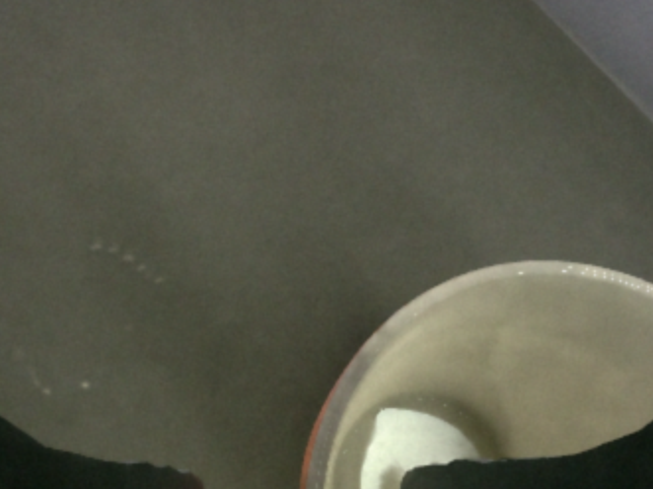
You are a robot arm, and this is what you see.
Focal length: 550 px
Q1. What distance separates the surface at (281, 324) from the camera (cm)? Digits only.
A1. 19.1

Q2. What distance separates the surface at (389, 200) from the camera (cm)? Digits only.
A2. 21.2

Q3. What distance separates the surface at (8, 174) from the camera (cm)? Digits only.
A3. 20.1

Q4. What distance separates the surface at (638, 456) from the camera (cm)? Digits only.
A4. 3.1

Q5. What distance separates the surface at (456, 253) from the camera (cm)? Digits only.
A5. 20.7

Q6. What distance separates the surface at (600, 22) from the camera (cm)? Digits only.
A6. 28.2

